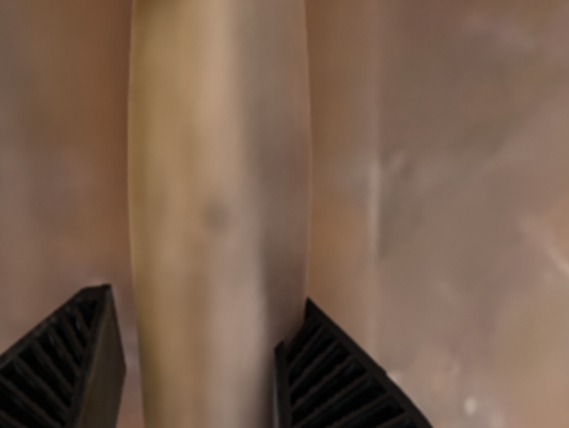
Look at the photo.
Prompt: How far into the scene is the spot at pixel <418, 342>, counting from the camera? In cm, please.
Response: 15.6

Prompt: How much more depth does the spot at pixel <67, 87> have than the spot at pixel <148, 322>? In cm, please.
Response: 4.3

Prompt: Which one is closer to the lens, the spot at pixel <325, 384> or the spot at pixel <106, 22>, in this image?
Response: spot at pixel <325, 384>

Prompt: If I'm looking through this camera, how far away is the spot at pixel <548, 249>? In cm, please.
Response: 15.4

Prompt: Guess how far the spot at pixel <465, 30> is from the lens. In cm, please.
Response: 14.3

Prompt: If you measured straight from the spot at pixel <465, 30> to the spot at pixel <148, 322> with a ruler, what would you get? In cm, please.
Response: 10.5

Prompt: Let me check the distance from the spot at pixel <548, 249> to the spot at pixel <325, 384>. In cm, please.
Response: 9.1

